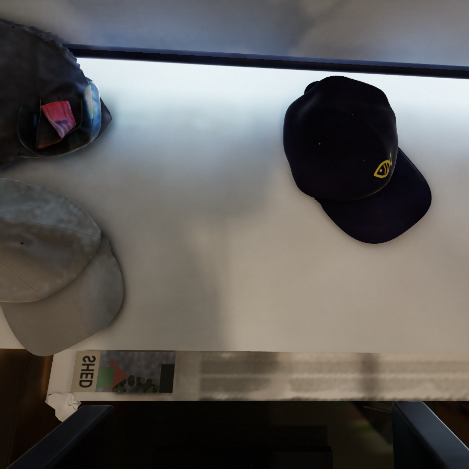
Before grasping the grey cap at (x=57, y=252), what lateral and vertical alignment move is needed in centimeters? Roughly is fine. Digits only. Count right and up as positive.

(-26, 4)

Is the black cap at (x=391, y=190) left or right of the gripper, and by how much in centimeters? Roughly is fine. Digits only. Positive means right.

18

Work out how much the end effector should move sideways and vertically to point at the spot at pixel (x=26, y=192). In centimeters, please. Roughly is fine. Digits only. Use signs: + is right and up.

(-30, 12)

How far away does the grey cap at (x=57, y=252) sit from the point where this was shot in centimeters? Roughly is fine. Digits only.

33

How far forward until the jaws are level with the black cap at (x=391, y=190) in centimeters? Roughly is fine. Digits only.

33

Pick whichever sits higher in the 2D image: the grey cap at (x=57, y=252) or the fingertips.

the grey cap at (x=57, y=252)

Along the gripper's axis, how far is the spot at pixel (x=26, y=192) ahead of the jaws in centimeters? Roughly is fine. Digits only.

27

